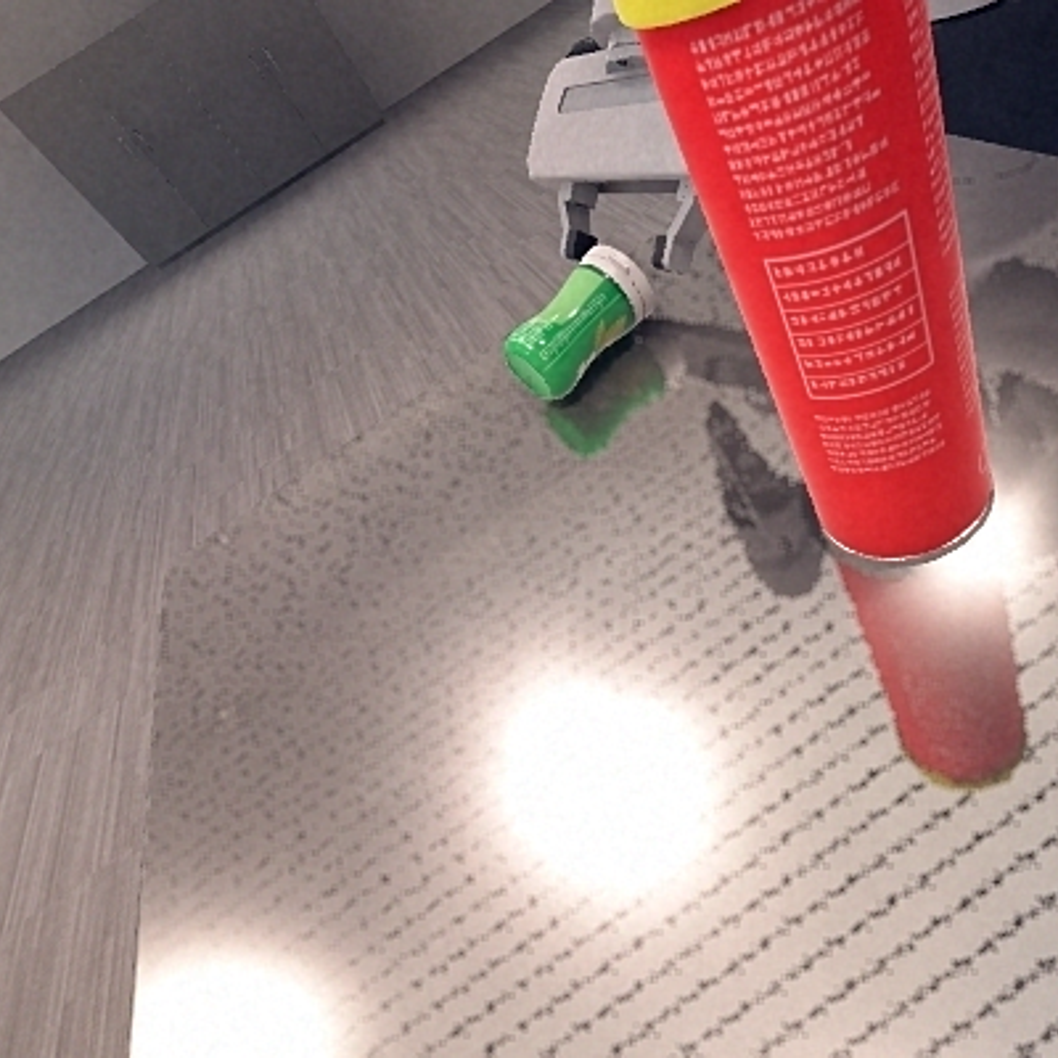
which is deeper the red chip can near (831, 136) or the green gum jar
=> the green gum jar
Edge to edge, how wide is the green gum jar? A rough figure will do.
=> roughly 4 cm
Quick question, how long is the green gum jar? A rough figure will do.
=> roughly 10 cm
